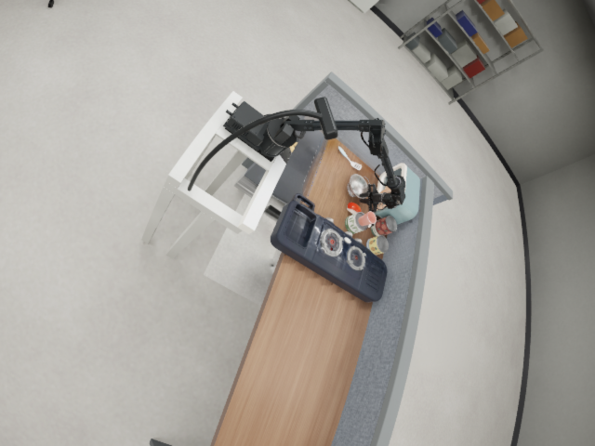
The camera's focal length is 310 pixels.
Input: Which one is more in the foreground, the silver metal colander located at (357, 182) or the point at (320, 254)?
Output: the point at (320, 254)
Input: Relative to the point at (273, 391), how far back does the dark blue stove located at (363, 281) sit? (in inches)
Output: 9.0 in
Input: At what distance from the camera does the point at (314, 328) appear? (in inches)
Output: 34.3 in
